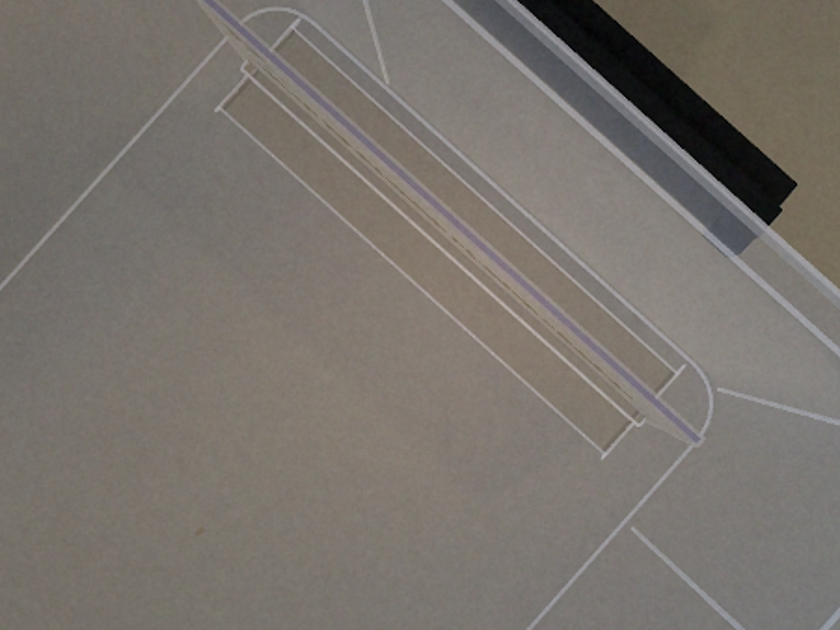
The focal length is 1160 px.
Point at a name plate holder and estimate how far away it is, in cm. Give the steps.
Pixel: (311, 122)
Opposite edges: (216, 27), (666, 432)
Size in pixels = √((666 - 216)² + (432 - 27)²) = 605 px
Actual size ≈ 21.2 cm
Depth = focal length · actual size / size in pixels = 1160 · 21.2 / 605 = 40.6 cm
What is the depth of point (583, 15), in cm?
32.2
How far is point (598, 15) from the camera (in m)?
0.323
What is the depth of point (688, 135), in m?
0.312
